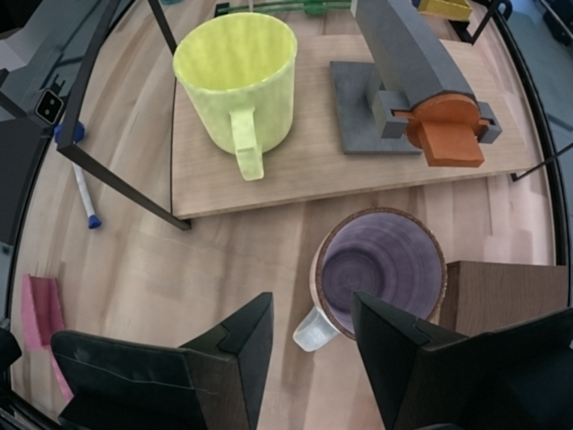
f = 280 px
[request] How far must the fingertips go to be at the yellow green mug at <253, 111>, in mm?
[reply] About 130 mm
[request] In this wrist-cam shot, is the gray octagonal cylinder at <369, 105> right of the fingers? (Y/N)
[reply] Y
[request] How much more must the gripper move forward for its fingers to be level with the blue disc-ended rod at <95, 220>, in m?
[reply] About 0.152 m
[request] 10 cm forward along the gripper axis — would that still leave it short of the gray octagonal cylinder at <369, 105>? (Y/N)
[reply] Y
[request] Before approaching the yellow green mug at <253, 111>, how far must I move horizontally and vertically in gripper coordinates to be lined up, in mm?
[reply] Left by 33 mm and up by 88 mm
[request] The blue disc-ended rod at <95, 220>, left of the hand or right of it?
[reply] Left
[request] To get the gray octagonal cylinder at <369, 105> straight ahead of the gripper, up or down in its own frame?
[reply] Up
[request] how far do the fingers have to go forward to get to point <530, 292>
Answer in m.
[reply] About 0.075 m
